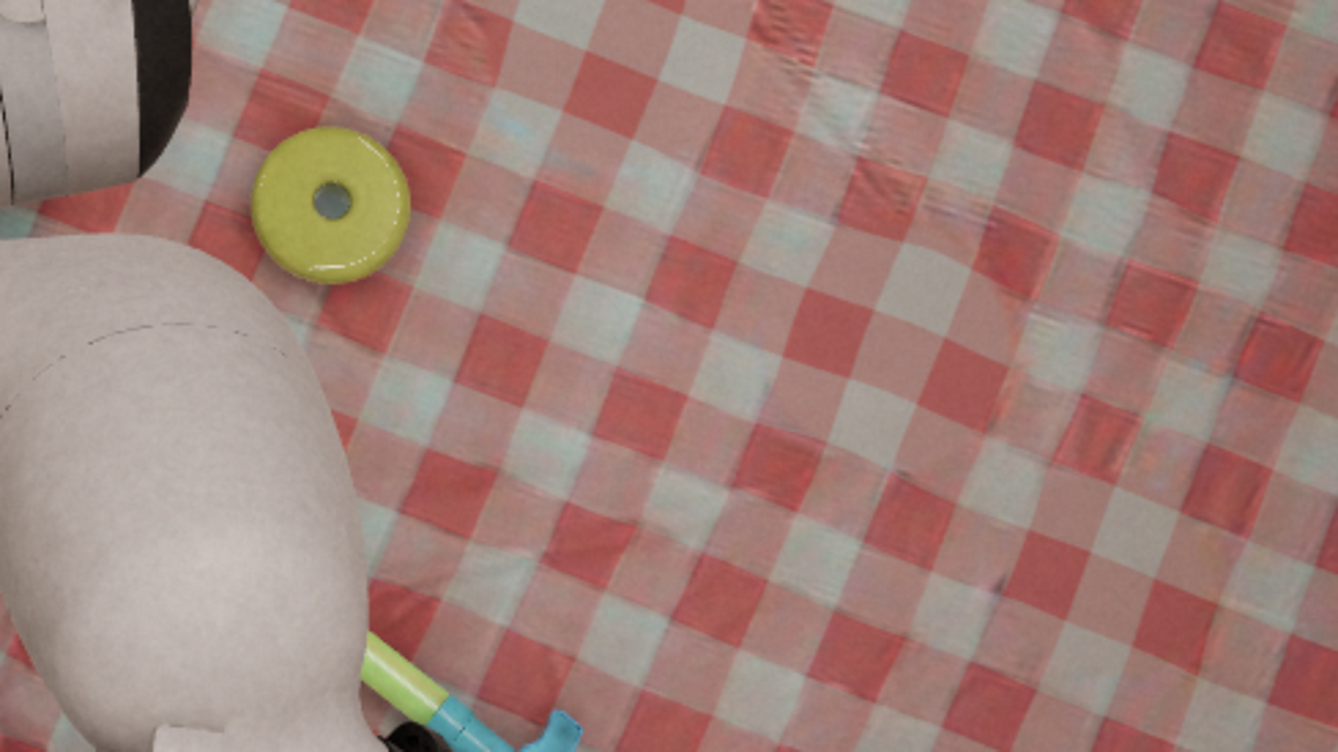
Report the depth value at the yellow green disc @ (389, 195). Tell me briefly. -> The distance between the lens and the yellow green disc @ (389, 195) is 1.92 metres.
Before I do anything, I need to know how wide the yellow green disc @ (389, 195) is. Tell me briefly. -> A gripper closing on the yellow green disc @ (389, 195) needs an opening of about 0.07 metres.
